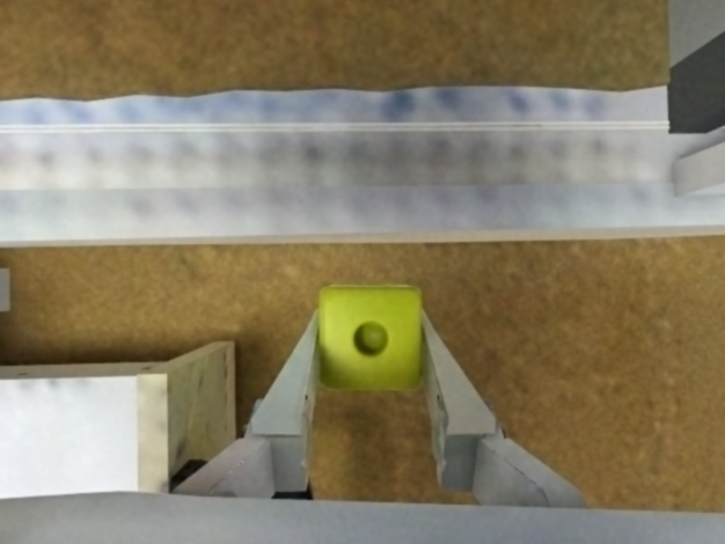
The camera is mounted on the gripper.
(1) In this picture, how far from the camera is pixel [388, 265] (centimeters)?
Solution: 44.8 cm
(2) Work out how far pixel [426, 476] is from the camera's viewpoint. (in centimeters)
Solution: 44.8 cm
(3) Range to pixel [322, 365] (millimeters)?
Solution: 160 mm
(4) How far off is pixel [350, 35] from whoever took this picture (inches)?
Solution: 8.1 in
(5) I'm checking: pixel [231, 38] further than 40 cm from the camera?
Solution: no
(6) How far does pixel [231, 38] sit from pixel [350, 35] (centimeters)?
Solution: 5.1 cm
